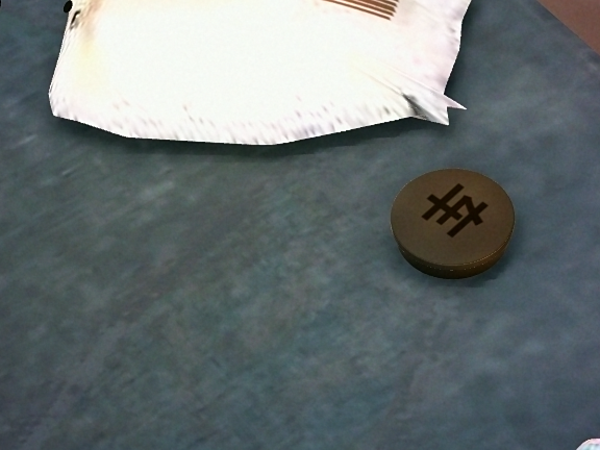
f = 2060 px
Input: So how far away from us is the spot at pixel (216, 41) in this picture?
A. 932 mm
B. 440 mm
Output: A. 932 mm
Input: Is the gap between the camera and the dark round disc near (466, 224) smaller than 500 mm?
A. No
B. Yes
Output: A. No
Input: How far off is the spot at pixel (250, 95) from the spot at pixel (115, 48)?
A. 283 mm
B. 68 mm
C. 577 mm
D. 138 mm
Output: B. 68 mm
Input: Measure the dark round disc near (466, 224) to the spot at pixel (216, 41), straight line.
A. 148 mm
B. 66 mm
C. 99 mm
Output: A. 148 mm
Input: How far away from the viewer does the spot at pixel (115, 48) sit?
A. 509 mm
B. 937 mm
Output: B. 937 mm
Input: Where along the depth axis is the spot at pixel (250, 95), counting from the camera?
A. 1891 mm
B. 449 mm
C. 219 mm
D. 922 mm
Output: D. 922 mm
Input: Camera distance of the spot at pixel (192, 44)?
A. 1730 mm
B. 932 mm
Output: B. 932 mm
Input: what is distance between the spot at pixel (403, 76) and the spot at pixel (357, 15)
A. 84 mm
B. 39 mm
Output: B. 39 mm
